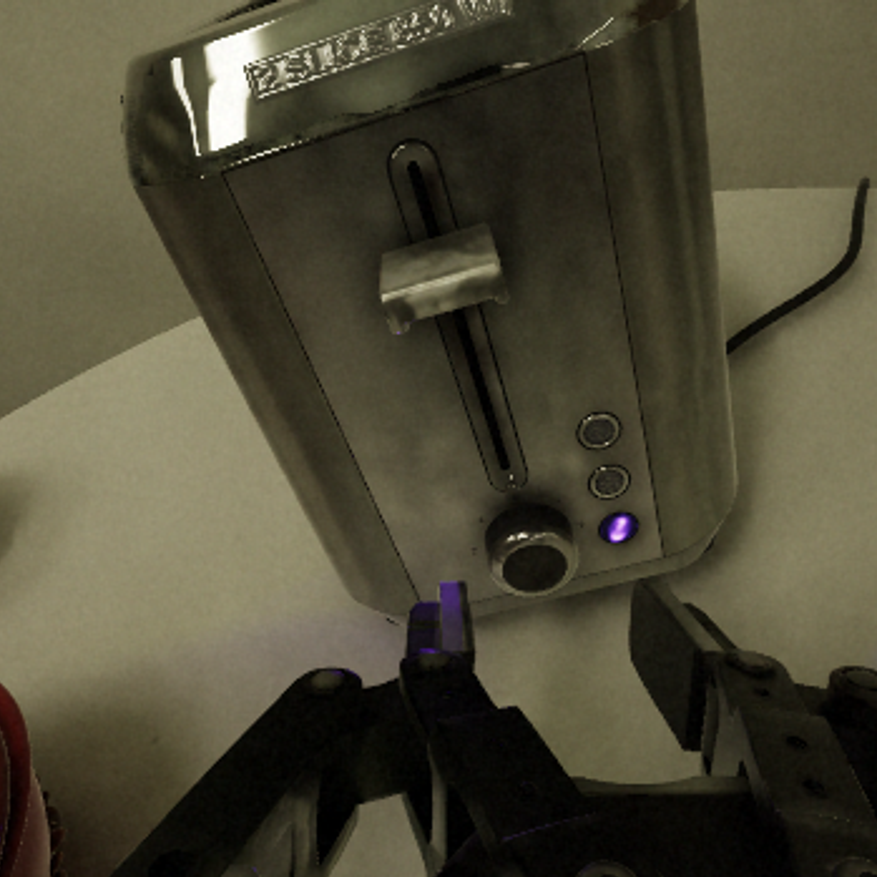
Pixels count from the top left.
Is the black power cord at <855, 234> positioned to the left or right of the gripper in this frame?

Right

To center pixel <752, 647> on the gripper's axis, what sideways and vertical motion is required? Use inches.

2.8 in to the right; 1.1 in down

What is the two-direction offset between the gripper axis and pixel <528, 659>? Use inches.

0.2 in to the right; 1.6 in down

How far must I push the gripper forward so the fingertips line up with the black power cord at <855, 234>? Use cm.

19.1 cm

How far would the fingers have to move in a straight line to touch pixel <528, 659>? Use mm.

65 mm

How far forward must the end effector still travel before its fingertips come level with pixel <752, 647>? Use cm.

3.1 cm

